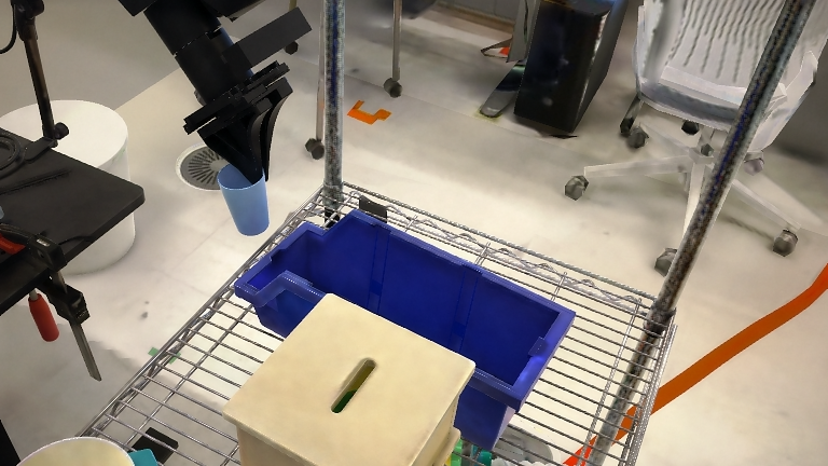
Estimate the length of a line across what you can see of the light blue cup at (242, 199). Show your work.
True size ≈ 4.4 cm
Opposite edges: (225, 201), (267, 197)
Size in pixels = √((267 - 225)² + (201 - 197)²) = 42 px
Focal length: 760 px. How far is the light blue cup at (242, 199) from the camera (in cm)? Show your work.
Depth = focal length · true size / size in pixels = 760 · 4.4 / 42 = 79.6 cm
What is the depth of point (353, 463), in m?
0.558
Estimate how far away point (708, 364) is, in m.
1.878
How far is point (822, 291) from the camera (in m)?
2.103
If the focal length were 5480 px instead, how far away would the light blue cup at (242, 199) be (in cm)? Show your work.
Depth = focal length · true size / size in pixels = 5480 · 4.4 / 42 = 574.1 cm
